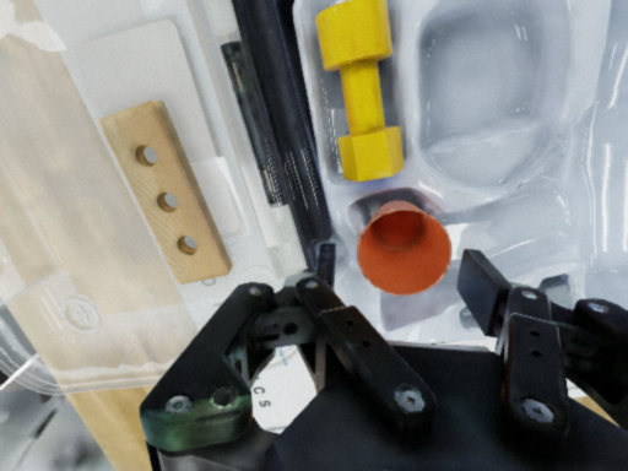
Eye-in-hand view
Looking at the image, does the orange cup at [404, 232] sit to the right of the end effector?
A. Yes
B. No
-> A
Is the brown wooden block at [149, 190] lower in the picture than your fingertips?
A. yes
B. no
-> B
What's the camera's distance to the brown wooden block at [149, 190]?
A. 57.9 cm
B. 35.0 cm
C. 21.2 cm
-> C
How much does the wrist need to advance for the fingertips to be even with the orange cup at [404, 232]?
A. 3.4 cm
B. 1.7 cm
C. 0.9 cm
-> A
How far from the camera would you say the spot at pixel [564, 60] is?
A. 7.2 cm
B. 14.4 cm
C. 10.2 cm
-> B
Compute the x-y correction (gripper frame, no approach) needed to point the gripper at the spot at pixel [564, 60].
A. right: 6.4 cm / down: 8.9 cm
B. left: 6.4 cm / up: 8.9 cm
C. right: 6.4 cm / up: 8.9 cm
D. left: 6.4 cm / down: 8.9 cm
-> C
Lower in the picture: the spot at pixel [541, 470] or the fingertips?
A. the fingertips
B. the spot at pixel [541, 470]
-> B
